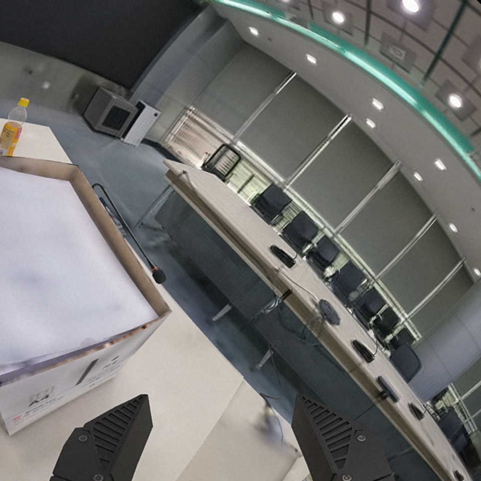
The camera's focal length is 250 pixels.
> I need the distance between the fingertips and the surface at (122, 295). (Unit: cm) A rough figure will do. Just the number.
19
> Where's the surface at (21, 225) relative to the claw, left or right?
left
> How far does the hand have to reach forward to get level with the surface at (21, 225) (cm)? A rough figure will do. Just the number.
8
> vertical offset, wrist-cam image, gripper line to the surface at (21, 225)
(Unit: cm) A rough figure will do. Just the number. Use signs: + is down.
-13
